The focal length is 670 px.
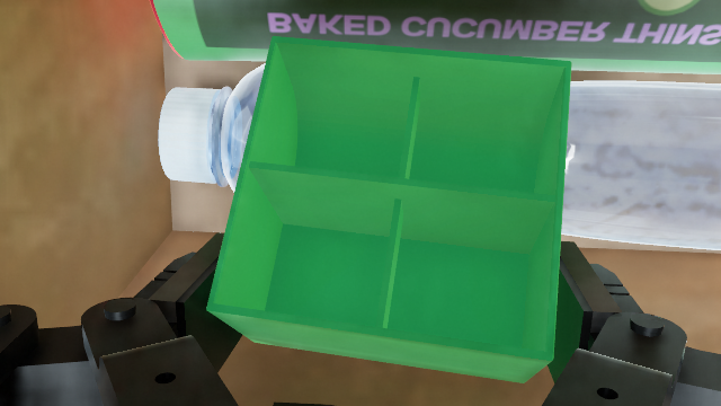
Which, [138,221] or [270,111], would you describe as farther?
[138,221]

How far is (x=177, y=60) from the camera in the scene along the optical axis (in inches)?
10.45

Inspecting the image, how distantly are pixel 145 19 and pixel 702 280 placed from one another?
232 millimetres

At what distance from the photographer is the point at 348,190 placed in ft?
0.46

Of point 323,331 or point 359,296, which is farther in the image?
point 359,296

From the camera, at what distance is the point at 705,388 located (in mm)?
101

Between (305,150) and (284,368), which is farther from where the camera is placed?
(284,368)

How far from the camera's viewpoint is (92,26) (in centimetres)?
20.2

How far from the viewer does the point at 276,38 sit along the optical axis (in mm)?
145

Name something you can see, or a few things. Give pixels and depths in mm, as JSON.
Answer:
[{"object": "green box", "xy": [339, 215], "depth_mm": 156}]

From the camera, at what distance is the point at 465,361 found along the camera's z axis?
133 millimetres

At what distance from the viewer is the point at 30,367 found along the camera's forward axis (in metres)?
0.10

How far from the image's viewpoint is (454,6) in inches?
7.43

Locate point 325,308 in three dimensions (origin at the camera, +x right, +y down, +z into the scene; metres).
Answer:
(-0.008, 0.025, 0.160)

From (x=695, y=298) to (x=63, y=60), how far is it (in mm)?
228

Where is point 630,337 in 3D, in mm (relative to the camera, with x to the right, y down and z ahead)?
(42, 21, 105)

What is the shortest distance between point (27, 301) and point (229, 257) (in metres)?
0.08

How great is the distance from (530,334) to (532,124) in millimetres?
49
